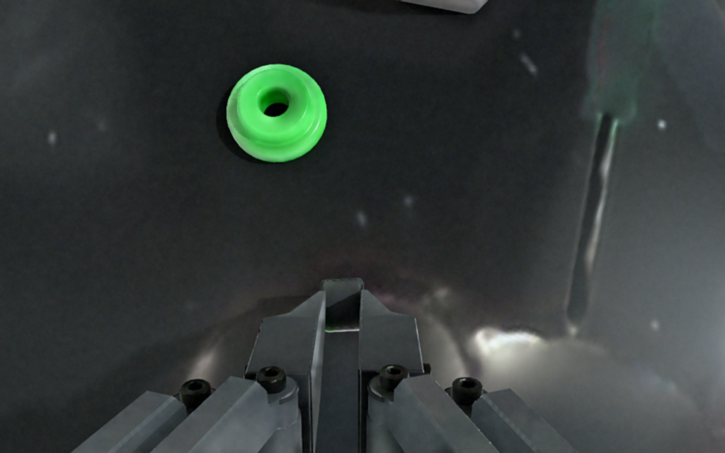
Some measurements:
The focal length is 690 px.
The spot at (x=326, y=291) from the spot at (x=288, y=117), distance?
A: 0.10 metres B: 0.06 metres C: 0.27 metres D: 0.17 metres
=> B
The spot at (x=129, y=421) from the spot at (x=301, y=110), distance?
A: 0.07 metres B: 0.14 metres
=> B
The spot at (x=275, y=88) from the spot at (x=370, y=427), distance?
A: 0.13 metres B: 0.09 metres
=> A
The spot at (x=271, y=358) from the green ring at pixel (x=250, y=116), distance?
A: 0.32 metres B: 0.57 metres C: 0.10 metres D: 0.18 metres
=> C
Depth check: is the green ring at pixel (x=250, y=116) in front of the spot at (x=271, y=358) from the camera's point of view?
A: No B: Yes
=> A
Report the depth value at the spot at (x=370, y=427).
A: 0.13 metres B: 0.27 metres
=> A
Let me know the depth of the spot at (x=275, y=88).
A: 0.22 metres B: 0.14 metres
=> A
